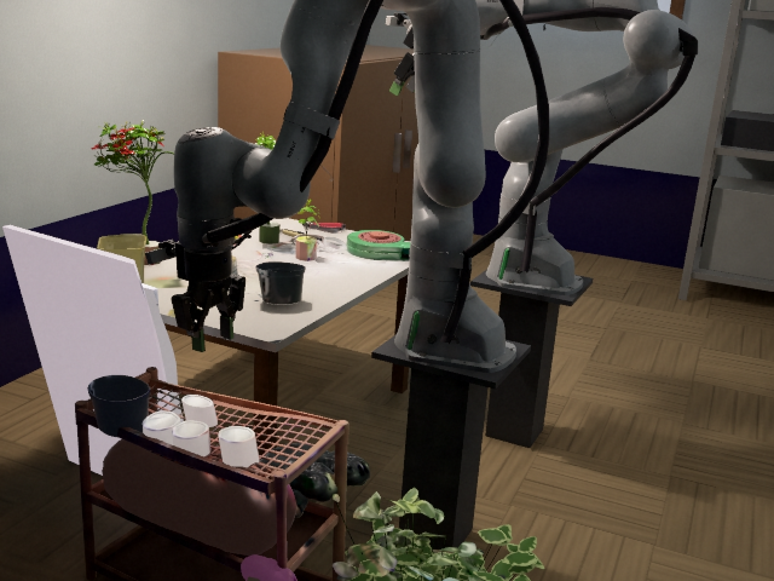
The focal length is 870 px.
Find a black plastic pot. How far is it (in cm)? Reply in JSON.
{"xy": [287, 288], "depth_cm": 176.3}
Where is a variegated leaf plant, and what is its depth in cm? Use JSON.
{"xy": [419, 561], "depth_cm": 139.8}
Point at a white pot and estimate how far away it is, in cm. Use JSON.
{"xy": [198, 407], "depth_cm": 141.9}
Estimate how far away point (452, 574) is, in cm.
139.9
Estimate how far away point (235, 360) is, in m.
2.484
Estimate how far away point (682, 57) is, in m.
1.777
